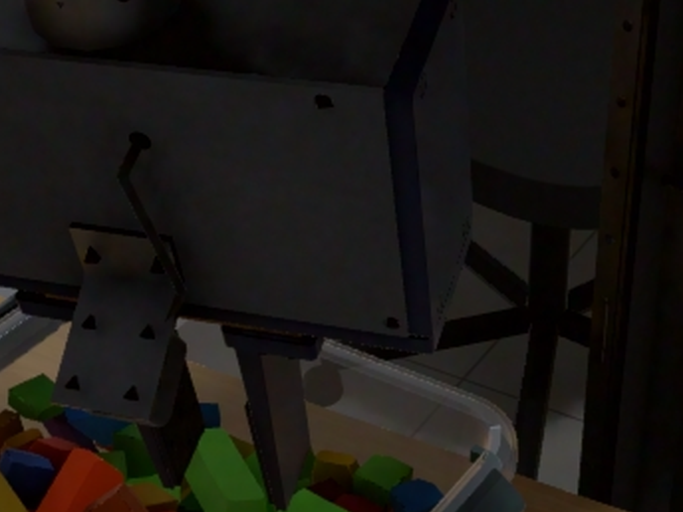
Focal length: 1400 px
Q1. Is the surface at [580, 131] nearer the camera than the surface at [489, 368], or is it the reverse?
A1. surface at [580, 131]

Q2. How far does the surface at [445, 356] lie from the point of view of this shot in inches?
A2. 80.0

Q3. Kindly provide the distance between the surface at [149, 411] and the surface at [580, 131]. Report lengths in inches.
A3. 50.8

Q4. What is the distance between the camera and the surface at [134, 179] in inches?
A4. 12.9

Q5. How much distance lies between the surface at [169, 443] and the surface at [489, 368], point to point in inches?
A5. 62.9

